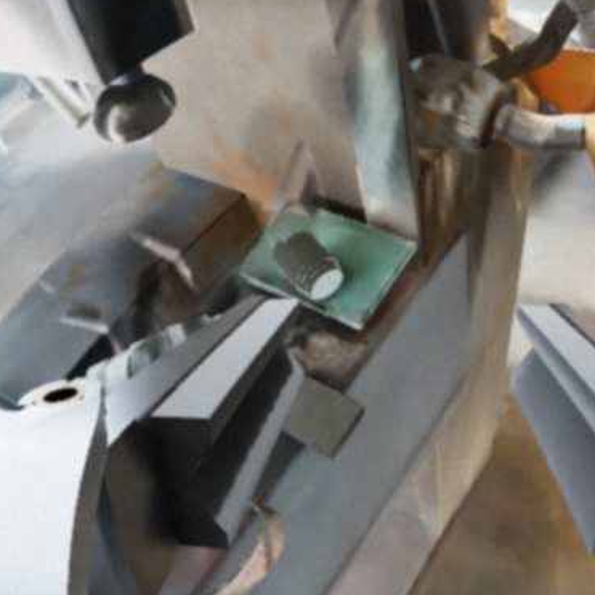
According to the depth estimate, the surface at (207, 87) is 42 centimetres from the camera.
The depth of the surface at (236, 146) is 46 centimetres.
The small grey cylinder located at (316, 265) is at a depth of 35 centimetres.
